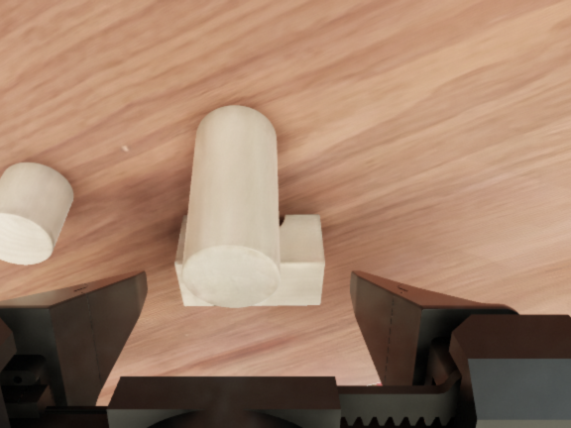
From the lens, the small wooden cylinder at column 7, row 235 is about 0.180 m away.
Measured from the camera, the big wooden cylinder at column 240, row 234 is 0.146 m away.
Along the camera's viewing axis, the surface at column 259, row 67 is 0.169 m out.
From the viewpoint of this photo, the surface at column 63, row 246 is 0.229 m away.
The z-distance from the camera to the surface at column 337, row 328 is 0.283 m.
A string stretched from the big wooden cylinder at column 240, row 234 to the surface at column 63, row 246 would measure 0.124 m.
